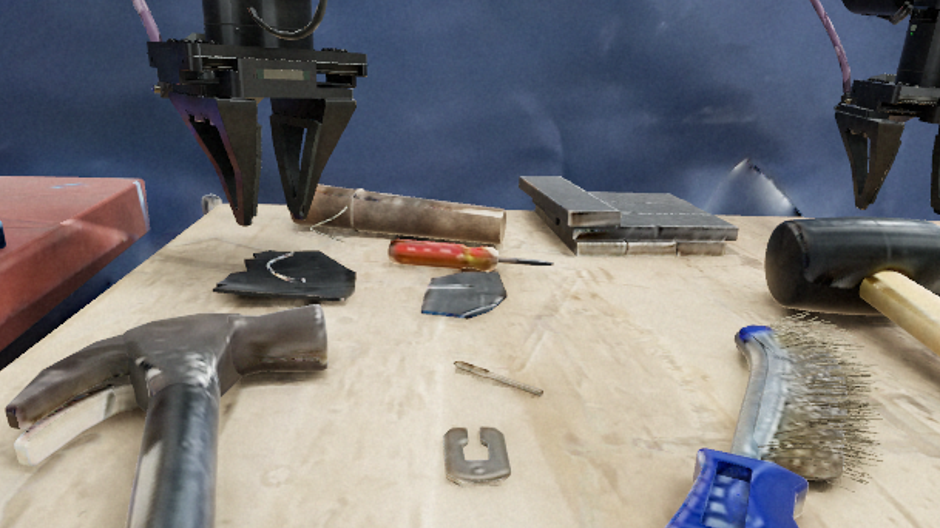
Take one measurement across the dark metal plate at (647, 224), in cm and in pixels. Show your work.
True size ~ 14.3 cm
Edges: (560, 226), (736, 226)
Size in the image = 736 - 560 = 176 px
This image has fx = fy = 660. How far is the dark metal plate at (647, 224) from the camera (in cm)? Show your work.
Depth = focal length * true size / size in the image = 660 * 14.3 / 176 = 53.6 cm
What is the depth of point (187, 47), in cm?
32.2
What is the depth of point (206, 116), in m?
0.35
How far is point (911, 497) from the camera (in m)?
0.24
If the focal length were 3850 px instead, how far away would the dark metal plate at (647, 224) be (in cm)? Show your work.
Depth = focal length * true size / size in the image = 3850 * 14.3 / 176 = 312.8 cm
